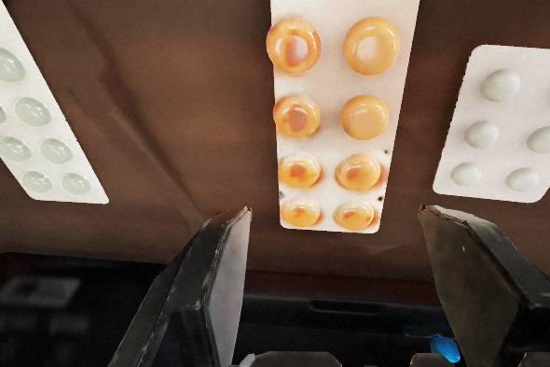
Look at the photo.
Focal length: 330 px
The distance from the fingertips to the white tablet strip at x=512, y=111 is 0.070 m.
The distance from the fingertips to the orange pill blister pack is 0.042 m.
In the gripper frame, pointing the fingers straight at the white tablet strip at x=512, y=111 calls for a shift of 0.061 m right and 0.029 m up.
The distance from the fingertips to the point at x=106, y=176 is 0.111 m.
